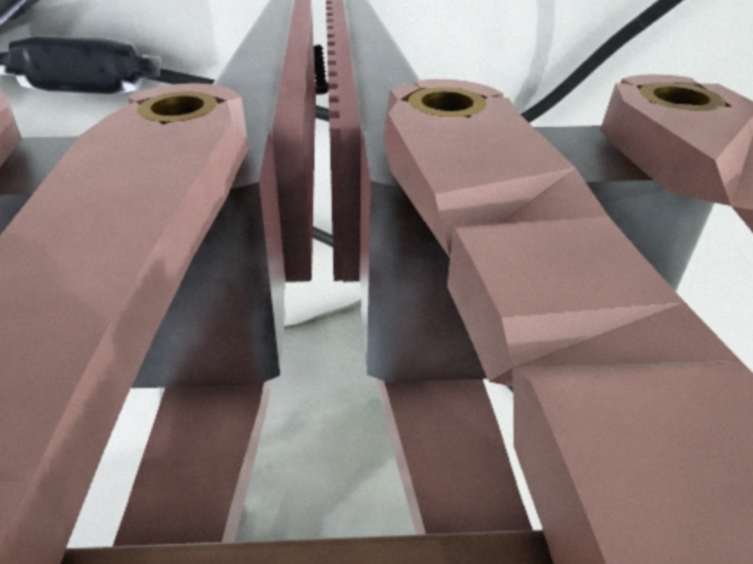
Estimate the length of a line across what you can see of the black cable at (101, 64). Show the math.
Real span: about 1.4 cm
Edge pixels: (100, 93), (103, 37)
Span in the image = sqrt((103 - 100)^2 + (93 - 37)^2) = 56 px
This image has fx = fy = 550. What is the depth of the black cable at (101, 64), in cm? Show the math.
Depth = focal length * real span / span in the image = 550 * 1.4 / 56 = 13.8 cm
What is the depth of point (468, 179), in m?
0.033
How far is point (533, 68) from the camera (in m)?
0.159
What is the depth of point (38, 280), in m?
0.025
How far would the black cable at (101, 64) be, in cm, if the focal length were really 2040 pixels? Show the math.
Depth = focal length * real span / span in the image = 2040 * 1.4 / 56 = 51.0 cm
